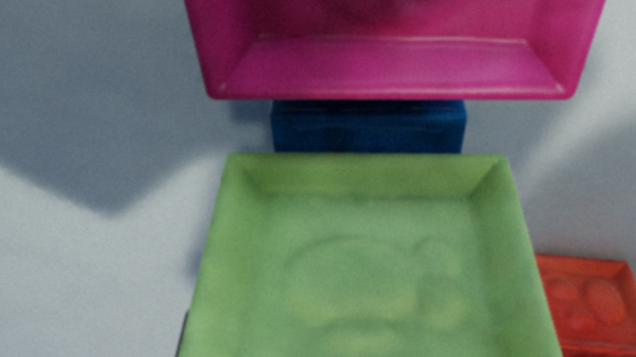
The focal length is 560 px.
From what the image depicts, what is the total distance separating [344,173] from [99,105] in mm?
148

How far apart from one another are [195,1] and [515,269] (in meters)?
0.060

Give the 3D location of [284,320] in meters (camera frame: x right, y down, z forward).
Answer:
(-0.005, 0.022, 0.084)

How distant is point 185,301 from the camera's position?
0.310 meters

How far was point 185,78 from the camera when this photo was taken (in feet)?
0.685

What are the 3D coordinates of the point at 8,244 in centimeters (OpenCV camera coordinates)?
(-15.1, 3.3, 28.1)

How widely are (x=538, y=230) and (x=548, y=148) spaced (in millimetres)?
51

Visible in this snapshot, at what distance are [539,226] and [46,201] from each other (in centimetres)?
22.7

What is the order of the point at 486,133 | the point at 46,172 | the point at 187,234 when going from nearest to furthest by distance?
the point at 486,133 < the point at 46,172 < the point at 187,234

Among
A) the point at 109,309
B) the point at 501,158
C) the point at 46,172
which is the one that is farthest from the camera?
the point at 109,309

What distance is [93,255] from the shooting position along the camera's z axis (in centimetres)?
28.4

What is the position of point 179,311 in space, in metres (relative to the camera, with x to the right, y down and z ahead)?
(-0.078, 0.076, 0.318)

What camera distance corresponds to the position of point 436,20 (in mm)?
76

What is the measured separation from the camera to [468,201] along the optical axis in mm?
101

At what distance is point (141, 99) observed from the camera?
216 mm

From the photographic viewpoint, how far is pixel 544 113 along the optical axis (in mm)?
213

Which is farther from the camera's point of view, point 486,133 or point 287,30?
point 486,133

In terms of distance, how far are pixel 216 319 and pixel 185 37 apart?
0.455 feet

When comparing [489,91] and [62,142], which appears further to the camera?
[62,142]

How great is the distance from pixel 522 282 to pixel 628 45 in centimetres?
14.7

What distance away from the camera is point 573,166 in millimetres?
231

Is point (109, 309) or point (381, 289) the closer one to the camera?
point (381, 289)

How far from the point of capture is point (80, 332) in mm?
337
